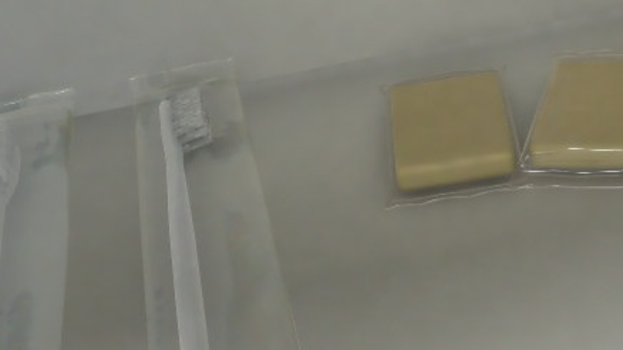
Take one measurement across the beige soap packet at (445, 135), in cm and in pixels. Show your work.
Physical size ≈ 3.7 cm
Endpoints: (387, 145), (514, 125)
Size in the image = sqrt((514 - 387)^2 + (145 - 125)^2) = 129 px
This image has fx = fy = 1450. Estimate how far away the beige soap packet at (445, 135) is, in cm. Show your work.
Depth = focal length * physical size / size in the image = 1450 * 3.7 / 129 = 41.6 cm
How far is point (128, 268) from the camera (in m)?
0.392
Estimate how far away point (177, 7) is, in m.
0.471
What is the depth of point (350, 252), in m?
0.385
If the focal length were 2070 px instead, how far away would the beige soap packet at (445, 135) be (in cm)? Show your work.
Depth = focal length * physical size / size in the image = 2070 * 3.7 / 129 = 59.4 cm
